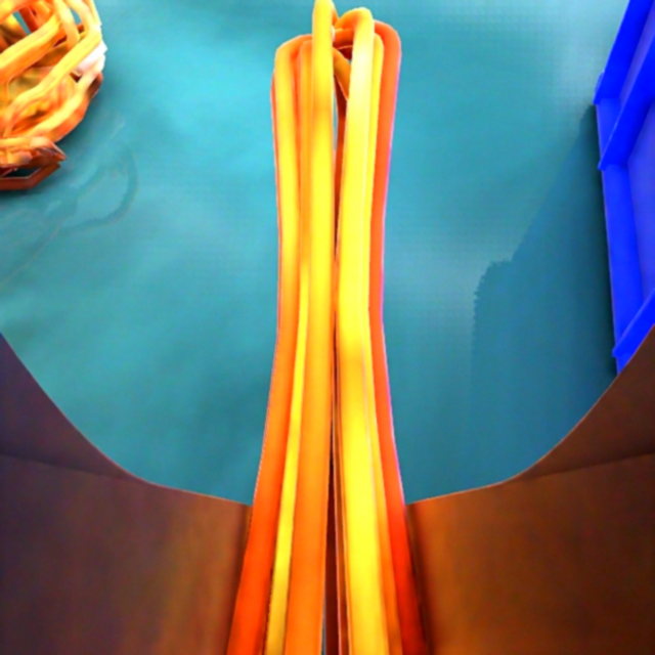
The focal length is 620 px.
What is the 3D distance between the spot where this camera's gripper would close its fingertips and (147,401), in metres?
0.098

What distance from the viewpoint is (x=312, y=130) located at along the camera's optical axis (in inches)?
5.19

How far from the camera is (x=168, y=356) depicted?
0.203 meters

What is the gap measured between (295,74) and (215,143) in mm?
113

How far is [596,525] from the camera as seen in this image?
3.5cm

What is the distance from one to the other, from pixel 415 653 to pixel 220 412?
4.83 inches

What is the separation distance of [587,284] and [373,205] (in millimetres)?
134

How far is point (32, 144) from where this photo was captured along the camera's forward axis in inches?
9.01

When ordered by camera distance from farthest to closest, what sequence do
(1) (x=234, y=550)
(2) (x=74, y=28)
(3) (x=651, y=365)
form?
1. (2) (x=74, y=28)
2. (1) (x=234, y=550)
3. (3) (x=651, y=365)

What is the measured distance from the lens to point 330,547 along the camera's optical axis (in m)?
0.103

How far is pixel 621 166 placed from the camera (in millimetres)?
246

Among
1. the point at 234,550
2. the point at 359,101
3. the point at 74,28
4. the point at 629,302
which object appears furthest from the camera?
the point at 74,28

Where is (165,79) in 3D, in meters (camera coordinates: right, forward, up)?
(-0.075, 0.288, 0.115)

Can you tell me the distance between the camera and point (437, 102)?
28.6 centimetres

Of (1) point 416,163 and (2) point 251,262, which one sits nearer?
(2) point 251,262

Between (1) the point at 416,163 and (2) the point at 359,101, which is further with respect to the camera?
(1) the point at 416,163

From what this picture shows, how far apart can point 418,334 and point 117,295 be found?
0.105 meters

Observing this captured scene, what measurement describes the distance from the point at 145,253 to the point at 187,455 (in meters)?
0.082

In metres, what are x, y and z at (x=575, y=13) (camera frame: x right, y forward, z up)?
(0.134, 0.336, 0.169)

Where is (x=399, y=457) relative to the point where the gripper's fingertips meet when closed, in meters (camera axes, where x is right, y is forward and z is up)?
(0.023, 0.073, -0.002)

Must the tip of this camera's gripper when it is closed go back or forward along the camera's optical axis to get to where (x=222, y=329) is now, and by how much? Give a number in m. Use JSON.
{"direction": "forward", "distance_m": 0.097}

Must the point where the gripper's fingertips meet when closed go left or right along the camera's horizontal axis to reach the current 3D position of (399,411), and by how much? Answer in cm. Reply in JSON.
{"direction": "right", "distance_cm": 2.4}

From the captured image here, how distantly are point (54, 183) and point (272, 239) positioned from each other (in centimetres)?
9.1

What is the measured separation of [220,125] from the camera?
271mm

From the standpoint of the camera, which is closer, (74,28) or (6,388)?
(6,388)

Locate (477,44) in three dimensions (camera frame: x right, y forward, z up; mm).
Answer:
(76, 315, 143)

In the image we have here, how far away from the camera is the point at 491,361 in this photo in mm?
207
